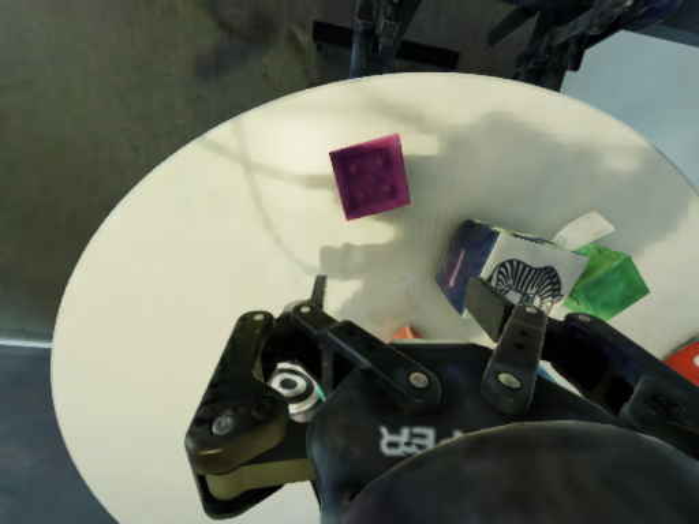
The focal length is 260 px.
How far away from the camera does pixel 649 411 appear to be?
70mm

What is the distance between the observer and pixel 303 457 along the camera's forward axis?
6.6 centimetres

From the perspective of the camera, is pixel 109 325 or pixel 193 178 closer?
pixel 193 178

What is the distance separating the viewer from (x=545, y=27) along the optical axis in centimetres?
29.7

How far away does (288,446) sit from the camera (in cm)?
6.8

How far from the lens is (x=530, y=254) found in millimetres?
202

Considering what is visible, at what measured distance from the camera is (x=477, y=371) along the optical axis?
0.085m

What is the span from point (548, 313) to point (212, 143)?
0.327 meters

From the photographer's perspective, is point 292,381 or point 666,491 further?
point 292,381

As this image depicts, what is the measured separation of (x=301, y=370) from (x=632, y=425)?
0.920 feet

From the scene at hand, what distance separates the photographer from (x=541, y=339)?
91 millimetres

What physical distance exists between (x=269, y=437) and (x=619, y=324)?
1.443ft

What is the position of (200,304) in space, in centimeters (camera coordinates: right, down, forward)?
(-16.7, 4.8, 29.4)

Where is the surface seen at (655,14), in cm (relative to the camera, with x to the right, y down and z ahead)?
(25.4, -20.6, 21.9)

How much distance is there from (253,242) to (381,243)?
13.4 centimetres

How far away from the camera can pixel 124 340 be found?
0.305 metres

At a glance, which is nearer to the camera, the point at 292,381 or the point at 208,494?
the point at 208,494
